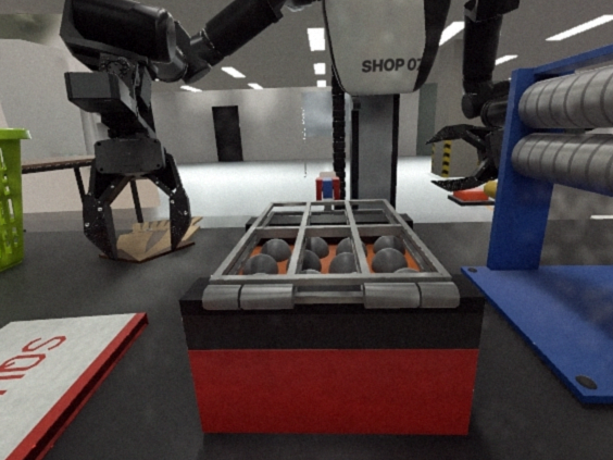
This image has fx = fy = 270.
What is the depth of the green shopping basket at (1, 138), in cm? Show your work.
Real size: about 18.8 cm
Opposite edges: (1, 128), (1, 271)
Size in pixels = 271 - 128 = 143 px
Distance from the camera = focal length * real size / size in pixels = 270 * 18.8 / 143 = 35.5 cm
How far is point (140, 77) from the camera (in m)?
0.398
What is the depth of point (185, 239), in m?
0.445
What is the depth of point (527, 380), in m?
0.187
